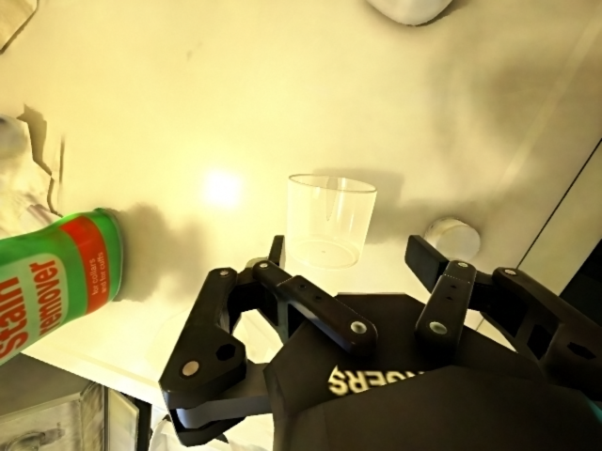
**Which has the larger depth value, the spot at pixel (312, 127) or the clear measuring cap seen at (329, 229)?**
spot at pixel (312, 127)

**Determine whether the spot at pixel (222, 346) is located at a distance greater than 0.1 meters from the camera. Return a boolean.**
False

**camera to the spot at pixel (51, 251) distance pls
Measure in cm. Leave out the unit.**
19.4

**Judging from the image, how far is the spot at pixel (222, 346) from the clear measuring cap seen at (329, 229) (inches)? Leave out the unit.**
3.8

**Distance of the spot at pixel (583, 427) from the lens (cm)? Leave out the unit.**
3.3

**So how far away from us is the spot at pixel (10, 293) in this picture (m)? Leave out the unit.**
0.171

